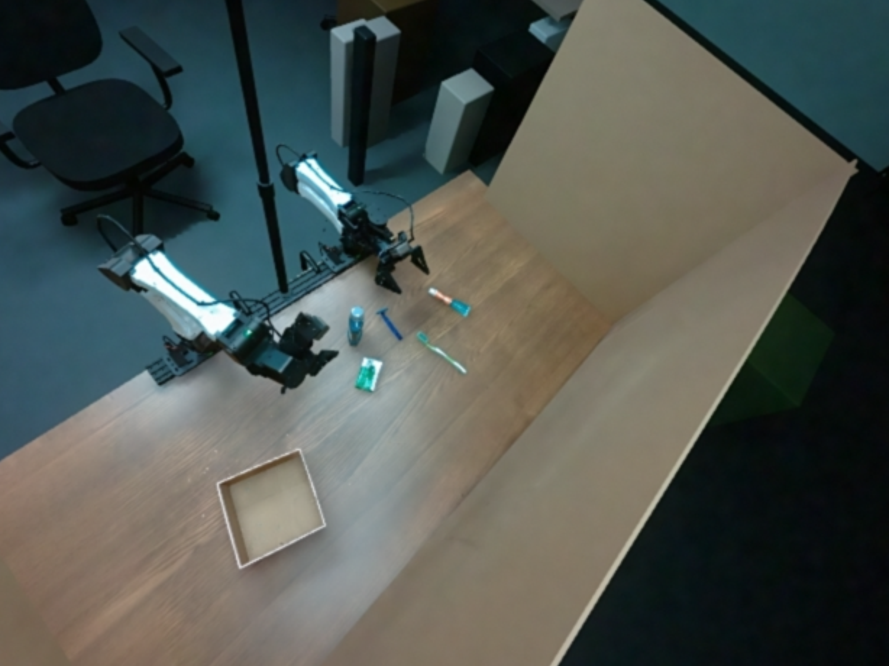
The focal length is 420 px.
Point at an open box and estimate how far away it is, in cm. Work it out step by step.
Position in the image: (259, 501)
Edges: (252, 467), (285, 546)
Size in pixels = √((285 - 252)² + (546 - 467)²) = 86 px
Actual size ≈ 20.2 cm
Distance = focal length · actual size / size in pixels = 420 · 20.2 / 86 = 98.7 cm
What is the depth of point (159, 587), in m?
0.917
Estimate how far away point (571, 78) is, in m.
1.128
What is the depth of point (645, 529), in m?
1.964
